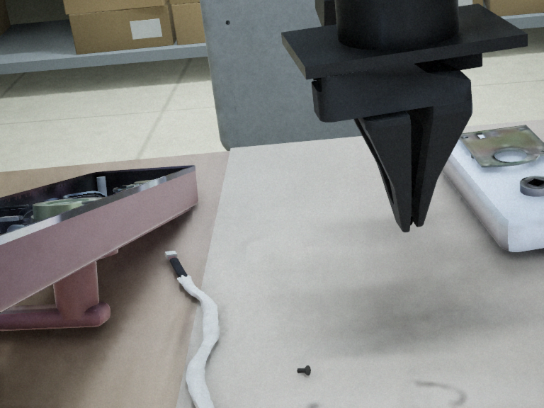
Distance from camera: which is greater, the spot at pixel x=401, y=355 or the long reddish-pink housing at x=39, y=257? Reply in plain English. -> Of the spot at pixel x=401, y=355 and the long reddish-pink housing at x=39, y=257, the one with the larger depth is the spot at pixel x=401, y=355.
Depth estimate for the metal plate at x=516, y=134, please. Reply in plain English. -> Along the camera's viewing axis, the metal plate at x=516, y=134 is 27.2 inches out.
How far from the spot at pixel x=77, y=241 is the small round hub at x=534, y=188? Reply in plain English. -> The Euclidean distance from the small round hub at x=534, y=188 to the spot at pixel x=77, y=241 measures 11.3 inches.
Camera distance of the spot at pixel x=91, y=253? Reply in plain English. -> In camera coordinates, the spot at pixel x=91, y=253 has a depth of 19.4 inches.
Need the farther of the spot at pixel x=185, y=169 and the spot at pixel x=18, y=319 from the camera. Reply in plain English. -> Ranking the spot at pixel x=185, y=169 and the spot at pixel x=18, y=319 by depth, the farther comes out as the spot at pixel x=185, y=169.
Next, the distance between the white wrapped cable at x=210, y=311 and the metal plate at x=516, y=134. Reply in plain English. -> As the crow flies, the white wrapped cable at x=210, y=311 to the metal plate at x=516, y=134 is 10.2 inches.
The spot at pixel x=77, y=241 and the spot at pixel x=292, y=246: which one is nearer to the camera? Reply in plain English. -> Of the spot at pixel x=292, y=246 and the spot at pixel x=77, y=241, the one nearer the lens is the spot at pixel x=77, y=241.
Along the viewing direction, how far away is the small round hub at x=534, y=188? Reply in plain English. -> The small round hub at x=534, y=188 sits 24.0 inches from the camera.
